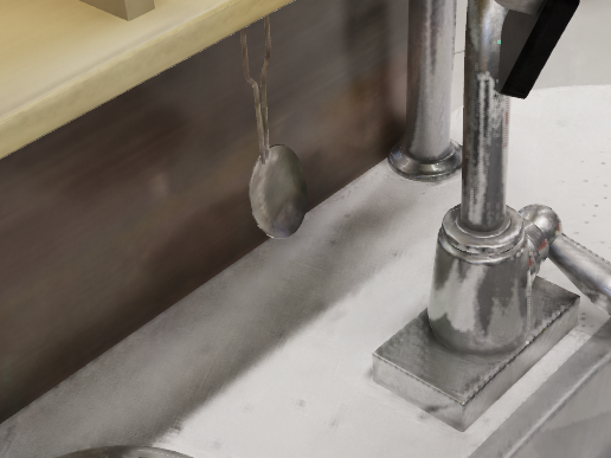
pixel (168, 27) camera depth (millimetres): 290
the tap lever near (539, 223) distance from lens (millimetres): 538
estimated 3D distance, the tap lever near (539, 223) to the grey metal disc near (278, 193) (millimetres): 120
camera depth of pixel (456, 220) (millimetres): 503
more distant: the grey metal disc near (278, 193) or pixel (471, 69): grey metal disc near (278, 193)
pixel (437, 367) behind pixel (43, 78) (depth) (millimetres): 243
foreground pick, pixel (487, 387) vs pixel (436, 14): pixel (487, 387)
